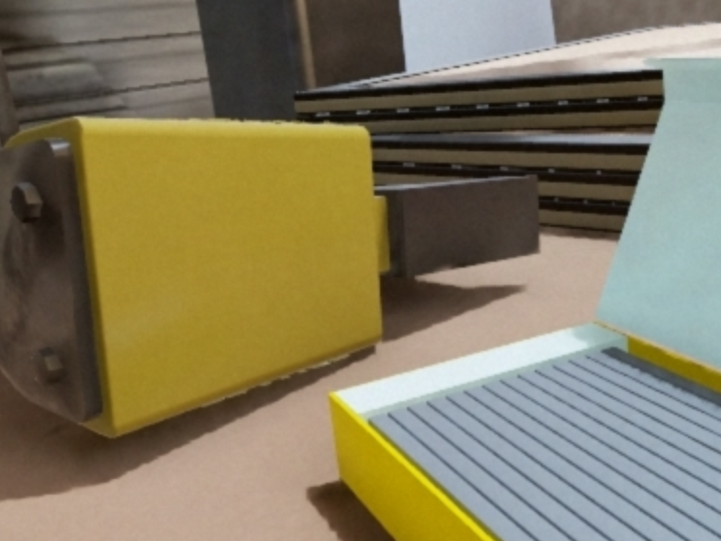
please estimate depth for point (659,501)
Answer: 120 mm
The framed panel seen at (535,113) is how far from the camera?
Answer: 381 mm
Estimate depth: point (442,136).
Answer: 402 mm
What distance separates the yellow pneumatic nail gun seen at (101,322) from the camera?
Answer: 181 mm
please estimate depth for point (510,28)
Answer: 1917 mm
Of point (479,497) and point (501,152), which lies nearer to the camera?
Answer: point (479,497)
How far is point (537,350) from where the picture was taken?
Answer: 178 mm
